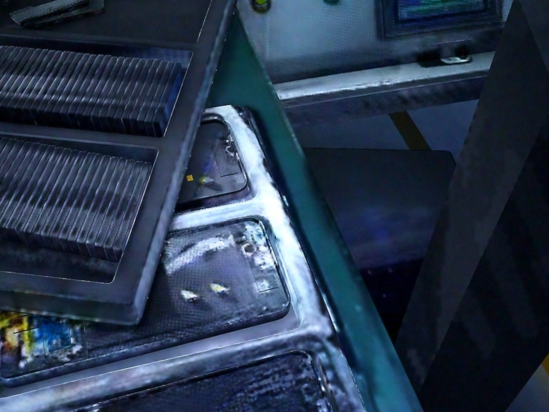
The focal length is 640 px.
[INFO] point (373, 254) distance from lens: 1196 mm
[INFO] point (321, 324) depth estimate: 340 mm
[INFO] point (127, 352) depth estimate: 327 mm
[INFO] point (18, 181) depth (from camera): 368 mm
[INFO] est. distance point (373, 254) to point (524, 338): 442 mm
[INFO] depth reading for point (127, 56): 471 mm
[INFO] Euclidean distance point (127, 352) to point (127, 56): 238 mm
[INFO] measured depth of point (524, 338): 776 mm
